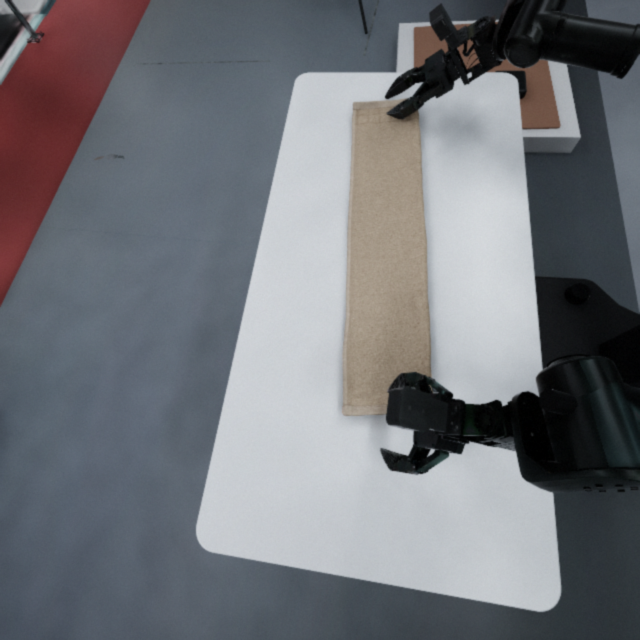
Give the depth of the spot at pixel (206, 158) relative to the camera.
2055 millimeters
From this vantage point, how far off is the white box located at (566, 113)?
1792 millimeters
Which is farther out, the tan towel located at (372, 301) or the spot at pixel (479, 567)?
The tan towel located at (372, 301)
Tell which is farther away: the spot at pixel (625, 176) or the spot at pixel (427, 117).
The spot at pixel (625, 176)
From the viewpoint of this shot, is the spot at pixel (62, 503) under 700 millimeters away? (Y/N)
N
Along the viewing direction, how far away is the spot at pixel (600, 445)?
335 millimeters
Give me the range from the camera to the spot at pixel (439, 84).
857 millimeters
